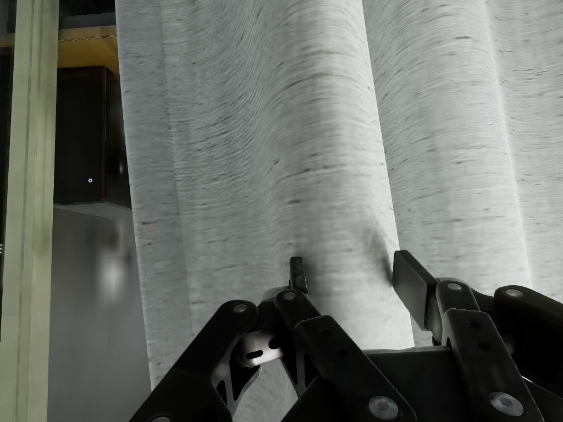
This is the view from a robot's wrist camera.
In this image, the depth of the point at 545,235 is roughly 28.5 cm.
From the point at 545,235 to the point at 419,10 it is 22.3 cm.
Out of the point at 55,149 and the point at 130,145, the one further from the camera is the point at 55,149.
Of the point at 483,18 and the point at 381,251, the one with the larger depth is the point at 483,18.
